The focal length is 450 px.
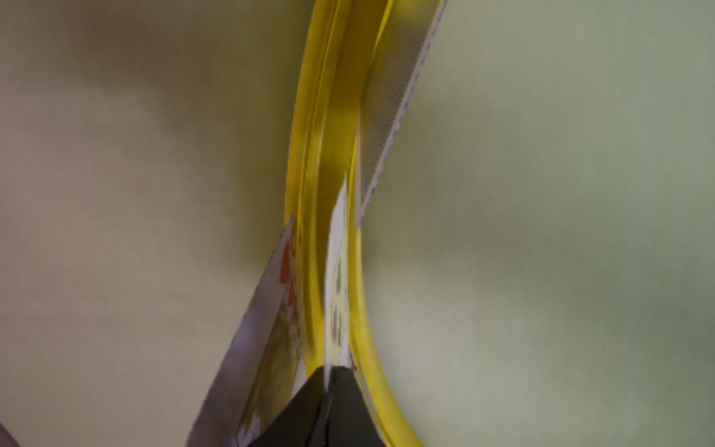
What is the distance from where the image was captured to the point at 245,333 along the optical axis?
0.275 ft

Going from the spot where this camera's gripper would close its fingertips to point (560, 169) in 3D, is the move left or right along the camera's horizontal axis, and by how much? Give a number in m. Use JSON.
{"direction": "right", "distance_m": 0.082}

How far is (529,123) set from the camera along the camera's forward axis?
0.159m

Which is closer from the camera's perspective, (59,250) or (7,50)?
(7,50)

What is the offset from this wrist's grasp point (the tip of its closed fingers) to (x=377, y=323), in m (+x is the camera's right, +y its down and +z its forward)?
(0.015, 0.006, 0.098)

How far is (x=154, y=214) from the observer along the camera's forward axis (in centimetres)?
17.1

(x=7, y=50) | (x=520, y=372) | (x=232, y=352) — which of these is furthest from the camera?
(x=520, y=372)

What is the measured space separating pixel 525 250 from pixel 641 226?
46 millimetres

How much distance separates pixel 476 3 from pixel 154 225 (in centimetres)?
13.9

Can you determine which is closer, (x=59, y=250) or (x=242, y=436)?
(x=242, y=436)

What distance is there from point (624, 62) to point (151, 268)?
19.0 centimetres

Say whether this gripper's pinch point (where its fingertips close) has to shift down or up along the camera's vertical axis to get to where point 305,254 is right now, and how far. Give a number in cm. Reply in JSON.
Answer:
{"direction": "up", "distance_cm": 2.9}

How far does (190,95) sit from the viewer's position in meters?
0.151

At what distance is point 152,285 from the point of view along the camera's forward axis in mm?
187

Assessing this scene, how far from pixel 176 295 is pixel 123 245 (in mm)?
30

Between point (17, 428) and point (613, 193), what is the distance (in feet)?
0.971

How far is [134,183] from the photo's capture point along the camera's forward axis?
0.165 meters

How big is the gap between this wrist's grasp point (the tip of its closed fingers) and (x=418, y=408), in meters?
0.142

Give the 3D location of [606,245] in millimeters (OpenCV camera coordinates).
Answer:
(102, 9, 185)

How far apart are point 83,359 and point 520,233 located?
20.0 cm

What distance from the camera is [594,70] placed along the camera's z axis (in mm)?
151

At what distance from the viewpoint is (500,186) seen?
0.559 feet

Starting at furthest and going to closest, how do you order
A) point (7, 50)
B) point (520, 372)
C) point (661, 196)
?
1. point (520, 372)
2. point (661, 196)
3. point (7, 50)

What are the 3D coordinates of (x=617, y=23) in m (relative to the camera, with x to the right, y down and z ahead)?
(0.083, -0.064, 0.144)

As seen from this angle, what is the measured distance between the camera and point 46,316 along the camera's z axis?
19.3 centimetres

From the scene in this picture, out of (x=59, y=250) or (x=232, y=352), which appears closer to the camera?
(x=232, y=352)

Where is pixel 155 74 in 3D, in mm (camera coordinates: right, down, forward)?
(-66, -49, 147)
